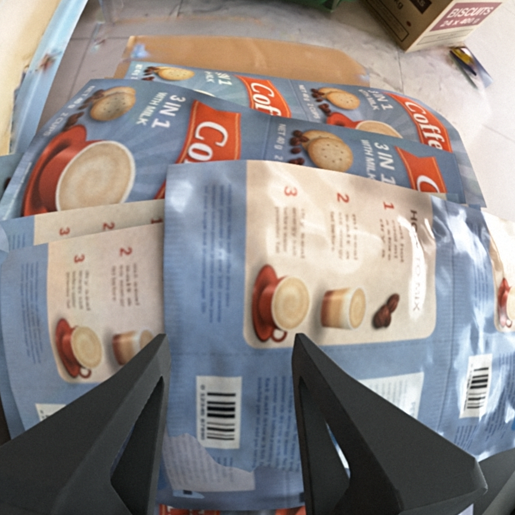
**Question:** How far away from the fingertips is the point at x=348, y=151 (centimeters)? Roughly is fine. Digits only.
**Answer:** 12

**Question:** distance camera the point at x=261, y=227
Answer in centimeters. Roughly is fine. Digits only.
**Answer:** 12

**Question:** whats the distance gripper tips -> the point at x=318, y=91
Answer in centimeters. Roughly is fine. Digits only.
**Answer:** 22

